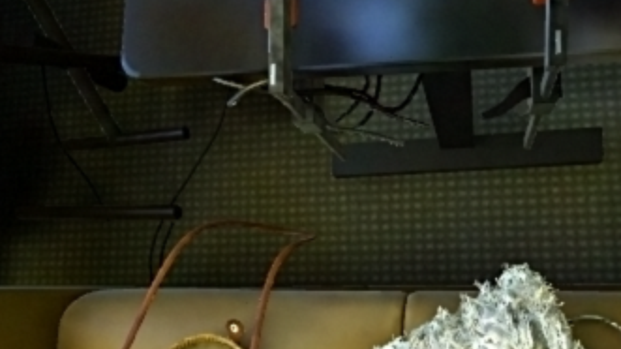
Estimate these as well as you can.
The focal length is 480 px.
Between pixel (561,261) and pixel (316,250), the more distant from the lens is pixel (316,250).
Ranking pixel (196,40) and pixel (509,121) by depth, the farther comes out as pixel (509,121).
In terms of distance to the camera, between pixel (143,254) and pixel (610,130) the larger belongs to pixel (143,254).
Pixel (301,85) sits 53.5 cm from the camera.
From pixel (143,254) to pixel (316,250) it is 48.3 cm.
